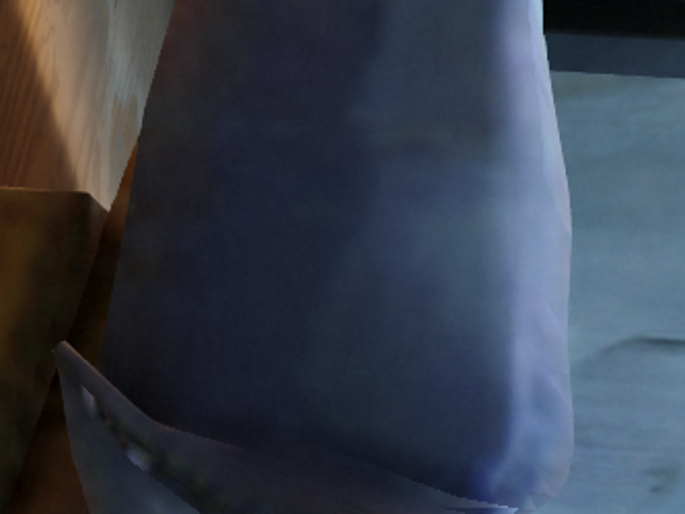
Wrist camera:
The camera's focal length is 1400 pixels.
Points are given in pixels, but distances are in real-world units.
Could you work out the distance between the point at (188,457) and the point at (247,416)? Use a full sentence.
The Euclidean distance from the point at (188,457) to the point at (247,416) measures 14 millimeters.

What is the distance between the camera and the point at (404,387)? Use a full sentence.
Along the camera's viewing axis, the point at (404,387) is 112 millimeters out.

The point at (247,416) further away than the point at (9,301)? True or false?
False

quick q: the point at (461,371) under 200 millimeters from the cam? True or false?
True

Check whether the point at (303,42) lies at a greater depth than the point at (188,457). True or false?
True

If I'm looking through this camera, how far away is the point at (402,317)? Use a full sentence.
The range from the camera to the point at (402,317) is 115 millimeters.

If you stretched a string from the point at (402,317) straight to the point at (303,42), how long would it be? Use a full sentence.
The segment joining the point at (402,317) and the point at (303,42) has a length of 30 millimeters.

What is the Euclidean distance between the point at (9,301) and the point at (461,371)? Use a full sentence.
A straight line from the point at (9,301) to the point at (461,371) would be 71 millimeters long.

